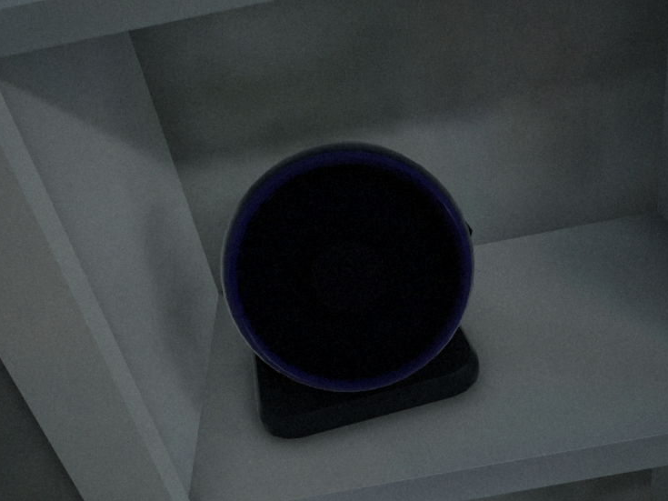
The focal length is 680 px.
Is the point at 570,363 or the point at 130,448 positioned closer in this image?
the point at 130,448

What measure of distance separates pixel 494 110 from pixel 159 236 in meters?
0.288

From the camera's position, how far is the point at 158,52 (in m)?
0.522

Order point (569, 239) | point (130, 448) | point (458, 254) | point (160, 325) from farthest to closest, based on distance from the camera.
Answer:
point (569, 239)
point (160, 325)
point (458, 254)
point (130, 448)

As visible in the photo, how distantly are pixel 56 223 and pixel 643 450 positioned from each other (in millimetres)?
365

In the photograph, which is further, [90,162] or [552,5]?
[552,5]

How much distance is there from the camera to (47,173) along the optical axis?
33.2 centimetres

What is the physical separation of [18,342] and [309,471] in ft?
0.672

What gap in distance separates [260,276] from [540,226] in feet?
0.979

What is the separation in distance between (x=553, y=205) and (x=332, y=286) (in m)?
0.284

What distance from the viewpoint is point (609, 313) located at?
518 mm

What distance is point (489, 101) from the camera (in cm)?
55.8

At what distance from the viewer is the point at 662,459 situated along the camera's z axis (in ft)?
1.412

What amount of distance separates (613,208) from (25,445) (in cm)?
50.9

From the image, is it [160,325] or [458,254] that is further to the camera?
[160,325]

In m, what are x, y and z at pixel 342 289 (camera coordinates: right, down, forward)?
(0.005, 0.024, 0.419)

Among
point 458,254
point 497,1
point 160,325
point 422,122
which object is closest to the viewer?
point 458,254

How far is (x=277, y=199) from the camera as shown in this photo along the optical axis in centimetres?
43.6

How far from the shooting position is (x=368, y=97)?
1.806ft

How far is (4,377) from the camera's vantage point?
0.350 m

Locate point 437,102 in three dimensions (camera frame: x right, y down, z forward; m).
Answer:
(0.085, -0.121, 0.556)

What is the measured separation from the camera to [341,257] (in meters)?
0.416

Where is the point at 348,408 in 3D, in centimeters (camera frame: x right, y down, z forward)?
(1.0, 10.7, 46.3)
